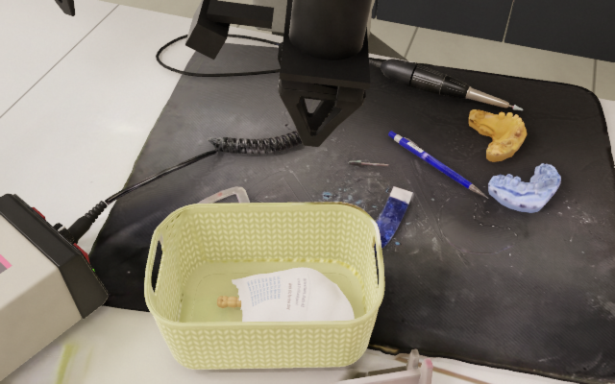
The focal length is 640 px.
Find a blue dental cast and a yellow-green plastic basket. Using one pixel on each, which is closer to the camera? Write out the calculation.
Blue dental cast: pixel (537, 188), depth ≈ 61.5 cm
Yellow-green plastic basket: pixel (199, 326), depth ≈ 45.4 cm
Comparison: 45.4 < 61.5
Answer: yellow-green plastic basket
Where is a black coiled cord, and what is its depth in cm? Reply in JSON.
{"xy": [262, 144], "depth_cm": 67.8}
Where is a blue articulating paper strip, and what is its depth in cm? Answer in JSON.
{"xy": [398, 204], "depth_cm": 62.9}
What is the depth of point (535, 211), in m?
0.629
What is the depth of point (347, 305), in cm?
52.1
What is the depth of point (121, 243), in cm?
60.4
